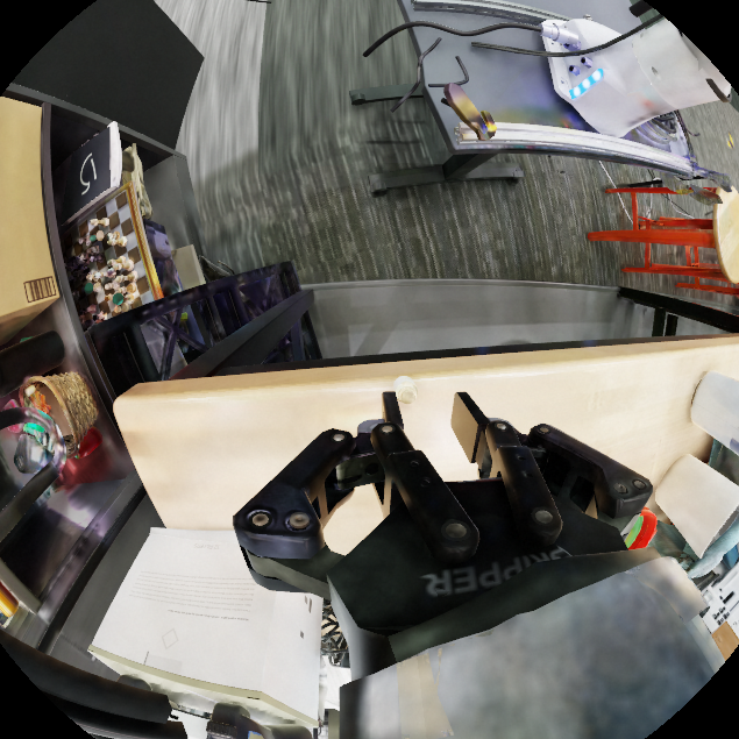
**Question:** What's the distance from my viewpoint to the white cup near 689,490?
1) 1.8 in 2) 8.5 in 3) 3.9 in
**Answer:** 2) 8.5 in

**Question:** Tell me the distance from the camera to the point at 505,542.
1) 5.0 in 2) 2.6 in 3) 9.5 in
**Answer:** 2) 2.6 in

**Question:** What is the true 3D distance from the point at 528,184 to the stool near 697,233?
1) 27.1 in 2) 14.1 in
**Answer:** 1) 27.1 in

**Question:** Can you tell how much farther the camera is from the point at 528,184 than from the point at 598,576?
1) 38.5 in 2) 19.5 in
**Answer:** 1) 38.5 in

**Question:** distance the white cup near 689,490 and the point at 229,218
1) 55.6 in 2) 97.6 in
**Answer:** 1) 55.6 in

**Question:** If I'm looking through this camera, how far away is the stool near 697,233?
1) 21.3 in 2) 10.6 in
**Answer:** 1) 21.3 in

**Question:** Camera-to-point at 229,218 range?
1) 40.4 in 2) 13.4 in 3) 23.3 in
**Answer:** 1) 40.4 in

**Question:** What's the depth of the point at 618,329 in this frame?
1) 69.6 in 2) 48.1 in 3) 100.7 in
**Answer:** 2) 48.1 in

